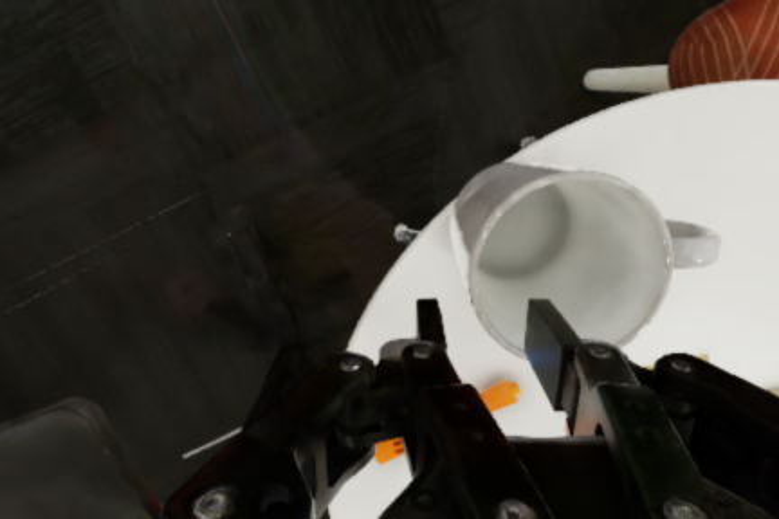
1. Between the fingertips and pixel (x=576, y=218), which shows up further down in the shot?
the fingertips
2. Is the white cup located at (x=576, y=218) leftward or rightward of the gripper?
right
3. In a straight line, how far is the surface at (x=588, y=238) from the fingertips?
approximately 14.6 cm
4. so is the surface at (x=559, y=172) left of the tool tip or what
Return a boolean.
false
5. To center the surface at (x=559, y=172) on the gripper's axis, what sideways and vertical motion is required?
3.8 cm right, 4.8 cm up
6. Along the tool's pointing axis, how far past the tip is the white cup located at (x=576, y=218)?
approximately 13.8 cm
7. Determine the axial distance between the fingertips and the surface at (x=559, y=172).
approximately 4.3 cm
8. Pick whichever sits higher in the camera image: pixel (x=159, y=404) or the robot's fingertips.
the robot's fingertips
